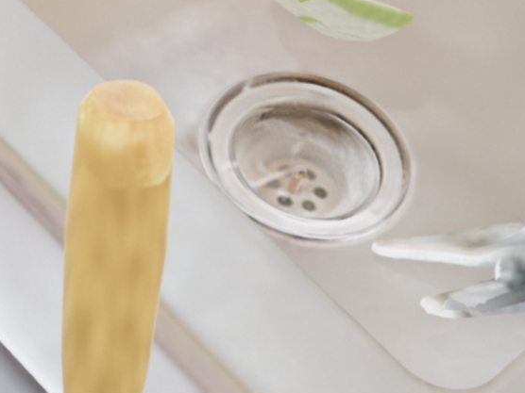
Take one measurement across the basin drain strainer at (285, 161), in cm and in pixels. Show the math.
Real size ≈ 8.6 cm
Opposite edges: (227, 152), (380, 177)
Size in the image = √((380 − 227)² + (177 − 152)²) = 155 px
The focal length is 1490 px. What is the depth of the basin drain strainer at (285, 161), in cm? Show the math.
Depth = focal length × real size / size in the image = 1490 × 8.6 / 155 = 82.7 cm
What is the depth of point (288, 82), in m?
0.836
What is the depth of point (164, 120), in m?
0.303
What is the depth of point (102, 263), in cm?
31.2
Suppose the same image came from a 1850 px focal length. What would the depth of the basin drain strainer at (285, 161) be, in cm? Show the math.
Depth = focal length × real size / size in the image = 1850 × 8.6 / 155 = 102.6 cm
